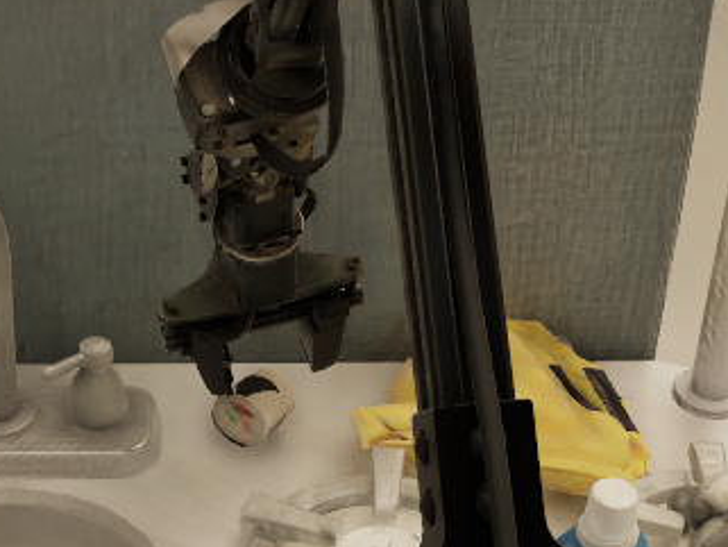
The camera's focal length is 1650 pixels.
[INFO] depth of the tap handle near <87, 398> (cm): 82.7
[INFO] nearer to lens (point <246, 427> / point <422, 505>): point <422, 505>
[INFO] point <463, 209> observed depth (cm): 39.3
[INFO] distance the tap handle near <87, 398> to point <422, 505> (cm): 46.5
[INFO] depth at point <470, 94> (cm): 39.6
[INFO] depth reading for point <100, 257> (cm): 87.4
